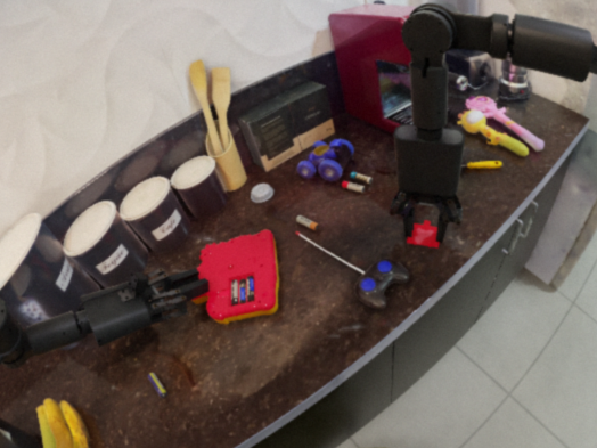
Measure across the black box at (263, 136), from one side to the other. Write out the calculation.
True span ≈ 12.1 cm
Edge pixels: (247, 143), (293, 125)
Span in pixels = √((293 - 247)² + (143 - 125)²) = 49 px
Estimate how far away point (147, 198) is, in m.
0.607
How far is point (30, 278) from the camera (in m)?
0.417
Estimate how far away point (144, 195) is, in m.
0.620
